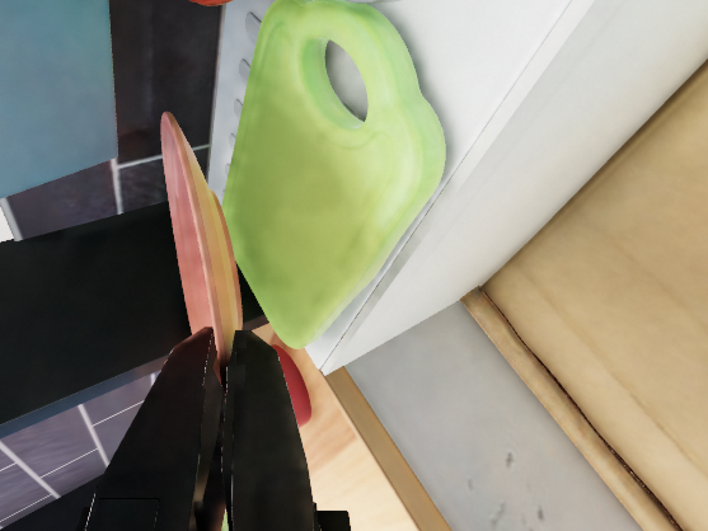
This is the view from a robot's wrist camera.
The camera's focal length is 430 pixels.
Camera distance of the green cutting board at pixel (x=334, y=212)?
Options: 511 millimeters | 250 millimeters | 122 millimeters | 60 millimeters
122 millimeters
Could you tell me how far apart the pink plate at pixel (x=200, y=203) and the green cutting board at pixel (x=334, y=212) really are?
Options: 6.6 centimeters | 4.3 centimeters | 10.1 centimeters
4.3 centimeters
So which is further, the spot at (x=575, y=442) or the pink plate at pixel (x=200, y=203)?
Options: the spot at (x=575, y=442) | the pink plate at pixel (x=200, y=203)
the spot at (x=575, y=442)
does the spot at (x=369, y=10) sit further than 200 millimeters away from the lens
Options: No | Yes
No
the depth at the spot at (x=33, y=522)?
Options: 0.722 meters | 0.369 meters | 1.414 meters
0.369 meters
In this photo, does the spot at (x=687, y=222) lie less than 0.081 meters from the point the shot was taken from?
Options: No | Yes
No
